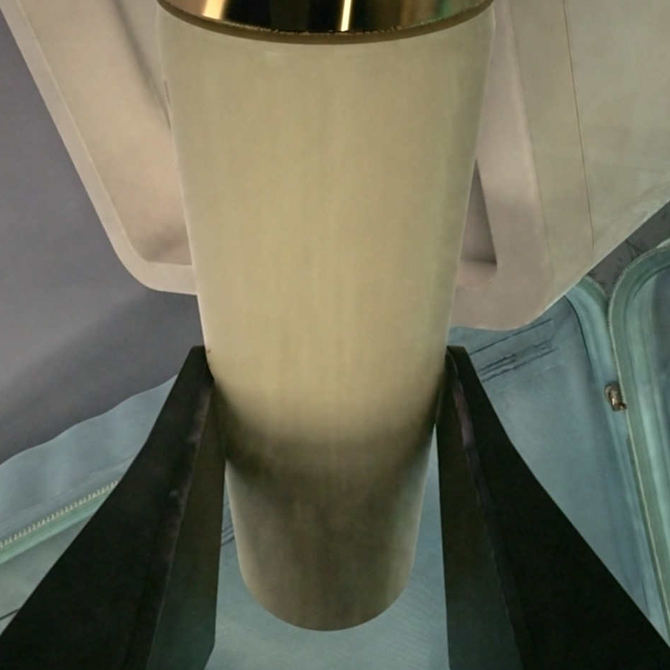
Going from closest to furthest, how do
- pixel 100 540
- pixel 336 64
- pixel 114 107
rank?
pixel 336 64, pixel 100 540, pixel 114 107

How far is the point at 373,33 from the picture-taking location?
77mm

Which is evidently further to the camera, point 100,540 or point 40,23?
point 40,23

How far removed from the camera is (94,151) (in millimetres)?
284

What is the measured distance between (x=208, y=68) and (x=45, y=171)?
1.133 feet

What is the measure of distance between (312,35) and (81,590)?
7.3 cm

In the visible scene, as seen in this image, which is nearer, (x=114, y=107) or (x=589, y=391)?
(x=114, y=107)

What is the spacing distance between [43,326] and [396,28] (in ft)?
1.226

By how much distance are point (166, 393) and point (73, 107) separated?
149mm

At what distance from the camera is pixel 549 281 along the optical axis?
18.6 cm

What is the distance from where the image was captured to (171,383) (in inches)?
14.77

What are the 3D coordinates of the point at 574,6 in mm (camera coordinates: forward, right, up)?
(170, 56, 77)

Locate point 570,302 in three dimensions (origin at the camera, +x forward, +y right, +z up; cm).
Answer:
(37.0, 11.9, 1.6)

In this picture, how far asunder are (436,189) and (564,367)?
0.303 meters

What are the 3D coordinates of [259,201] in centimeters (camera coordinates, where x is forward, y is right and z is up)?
(8.8, -0.9, 1.6)

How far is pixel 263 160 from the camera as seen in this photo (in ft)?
0.276

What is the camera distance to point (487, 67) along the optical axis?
9.0cm

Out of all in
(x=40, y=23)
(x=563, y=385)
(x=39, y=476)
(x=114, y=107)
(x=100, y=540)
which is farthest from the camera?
(x=563, y=385)

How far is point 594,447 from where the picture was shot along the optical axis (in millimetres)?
392

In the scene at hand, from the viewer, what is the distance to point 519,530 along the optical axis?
101 mm

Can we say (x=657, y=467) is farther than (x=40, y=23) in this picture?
Yes

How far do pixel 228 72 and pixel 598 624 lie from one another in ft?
0.259

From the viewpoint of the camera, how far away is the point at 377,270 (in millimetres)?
95
